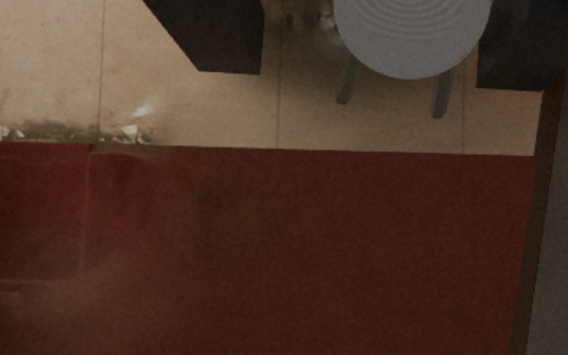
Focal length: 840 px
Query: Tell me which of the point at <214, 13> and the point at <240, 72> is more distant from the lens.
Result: the point at <240, 72>
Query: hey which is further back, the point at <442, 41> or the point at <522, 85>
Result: the point at <522, 85>
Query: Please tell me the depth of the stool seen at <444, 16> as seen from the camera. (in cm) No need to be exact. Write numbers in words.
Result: one hundred forty-two centimetres
